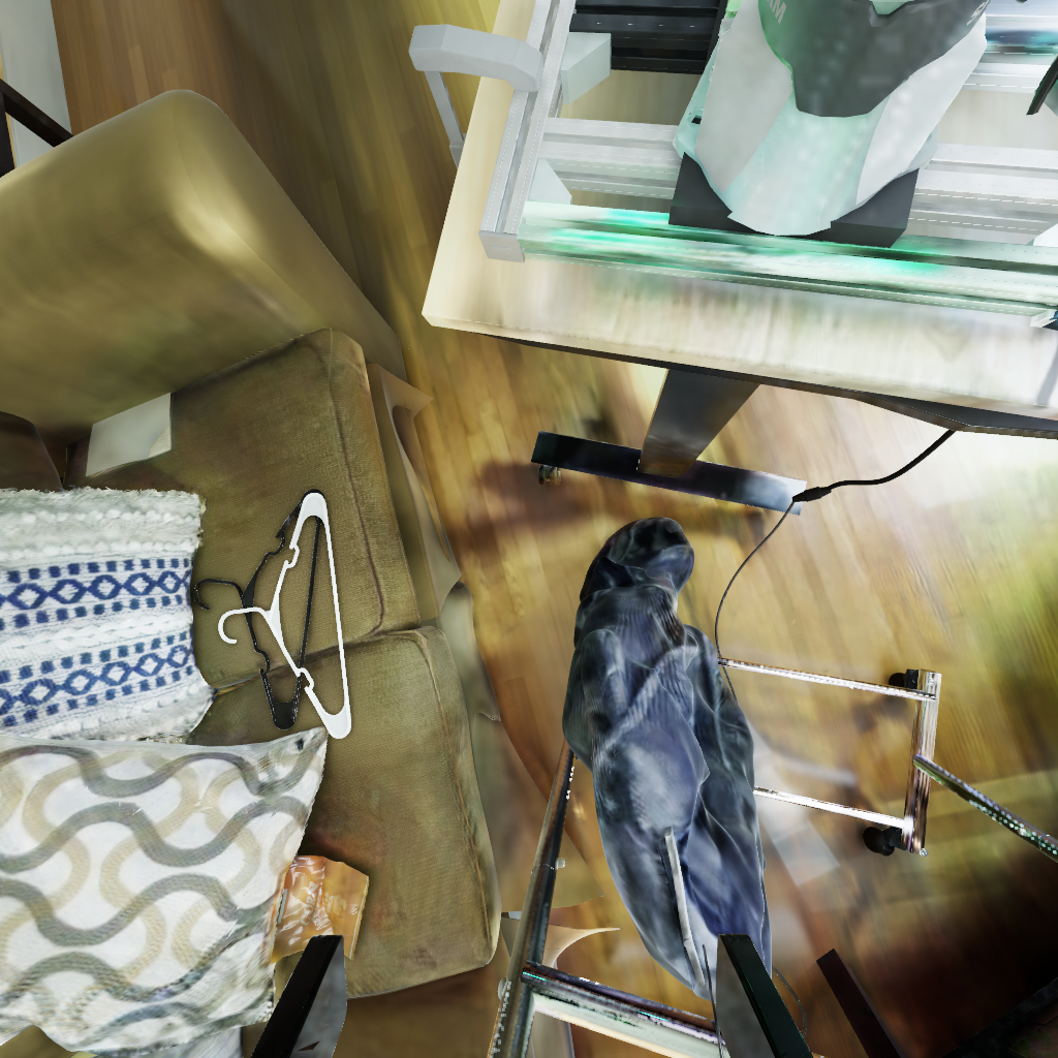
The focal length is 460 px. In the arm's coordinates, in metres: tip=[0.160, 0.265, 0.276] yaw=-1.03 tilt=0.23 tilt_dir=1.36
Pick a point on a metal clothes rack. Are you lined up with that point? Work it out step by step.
Metal clothes rack: pixel (525, 966)
Where the gripper would land: (587, 658)
Error right in the picture ≈ -0.040 m
Error up in the picture ≈ -0.186 m
Picture right, in the arm's axes = (cos(yaw), sin(yaw)) = (cos(-1.03), sin(-1.03)) = (0.515, -0.857)
Picture up, in the arm's axes = (-sin(yaw), cos(yaw)) = (0.857, 0.515)
Move = error right × picture right + error up × picture up = -0.040 × (0.515, -0.857) + (-0.186) × (0.857, 0.515) = (-0.180, -0.062) m
Goal = tip + move = (0.160, 0.265) + (-0.180, -0.062) = (-0.020, 0.203) m
Distance to move = √((-0.180)² + (-0.062)²) = 0.190 m
Lined up (within 0.02 m)? 0.190 ≥ 0.02, so no
